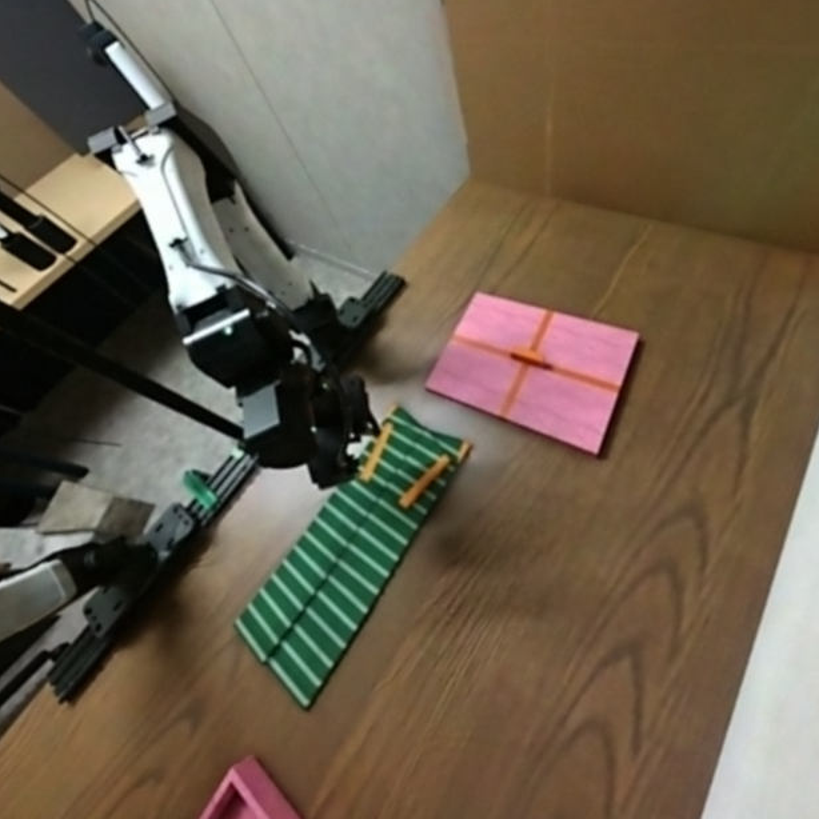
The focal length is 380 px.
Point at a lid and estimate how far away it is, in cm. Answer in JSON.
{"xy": [560, 400], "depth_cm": 61.9}
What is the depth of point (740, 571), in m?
0.480
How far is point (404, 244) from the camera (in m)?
1.465
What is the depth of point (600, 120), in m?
0.688
